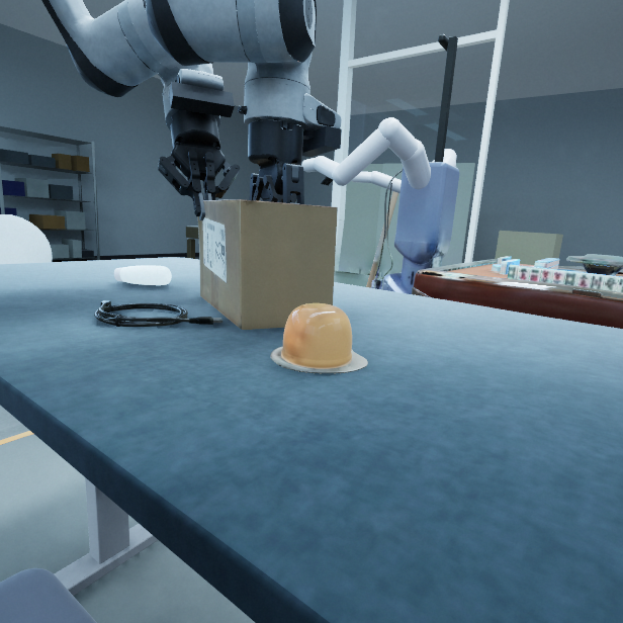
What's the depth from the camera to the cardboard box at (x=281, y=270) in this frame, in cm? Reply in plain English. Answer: Roughly 52.7 cm.
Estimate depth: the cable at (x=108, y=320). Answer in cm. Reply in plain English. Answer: Roughly 50.7 cm from the viewpoint.
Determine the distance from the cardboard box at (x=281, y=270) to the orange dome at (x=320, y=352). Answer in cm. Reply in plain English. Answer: roughly 16.6 cm
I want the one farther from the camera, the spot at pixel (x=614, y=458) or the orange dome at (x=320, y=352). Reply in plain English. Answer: I think the orange dome at (x=320, y=352).
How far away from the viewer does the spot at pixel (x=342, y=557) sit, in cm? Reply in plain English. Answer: Somewhere near 17.9 cm.
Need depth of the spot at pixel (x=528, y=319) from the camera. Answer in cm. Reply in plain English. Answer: About 69.7 cm.
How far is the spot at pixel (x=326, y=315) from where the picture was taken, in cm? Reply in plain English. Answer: I'd estimate 40.1 cm.
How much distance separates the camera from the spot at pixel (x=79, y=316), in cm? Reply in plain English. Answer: 54.4 cm, roughly.
